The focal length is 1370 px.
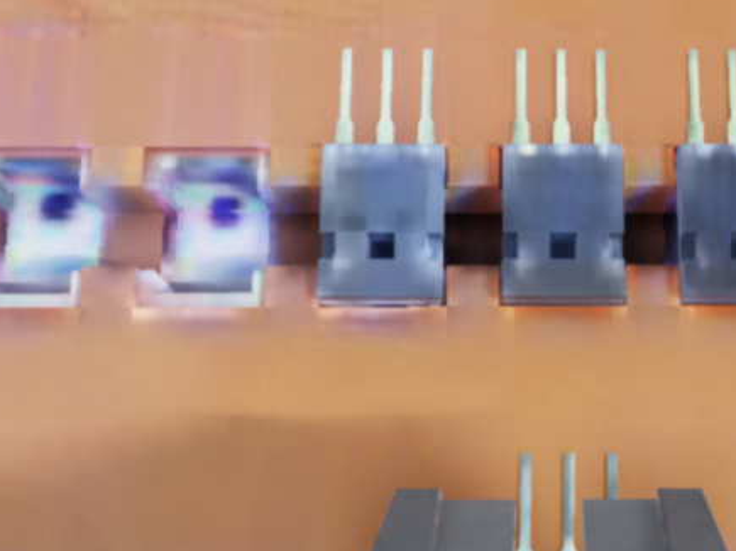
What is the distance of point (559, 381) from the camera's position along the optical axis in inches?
6.90

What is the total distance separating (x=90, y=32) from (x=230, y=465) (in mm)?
63

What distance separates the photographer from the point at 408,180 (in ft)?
0.591

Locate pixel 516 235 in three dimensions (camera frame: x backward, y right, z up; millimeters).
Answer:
(-179, 19, 5)

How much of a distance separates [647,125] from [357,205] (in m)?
0.040

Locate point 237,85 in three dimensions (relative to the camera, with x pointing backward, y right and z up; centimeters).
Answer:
(-18.9, -1.7, 2.6)

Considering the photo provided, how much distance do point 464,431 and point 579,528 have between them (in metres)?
0.019

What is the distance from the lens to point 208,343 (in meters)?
0.181

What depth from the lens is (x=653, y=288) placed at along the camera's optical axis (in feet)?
0.581

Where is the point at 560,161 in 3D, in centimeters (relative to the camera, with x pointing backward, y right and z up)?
(-17.9, 2.5, 1.5)

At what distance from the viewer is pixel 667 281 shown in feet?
0.581

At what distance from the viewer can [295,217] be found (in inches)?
7.77

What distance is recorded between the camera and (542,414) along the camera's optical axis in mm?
175

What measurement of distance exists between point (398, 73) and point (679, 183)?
0.134 ft

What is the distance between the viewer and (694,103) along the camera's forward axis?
0.182m

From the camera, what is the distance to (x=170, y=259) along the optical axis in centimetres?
19.7
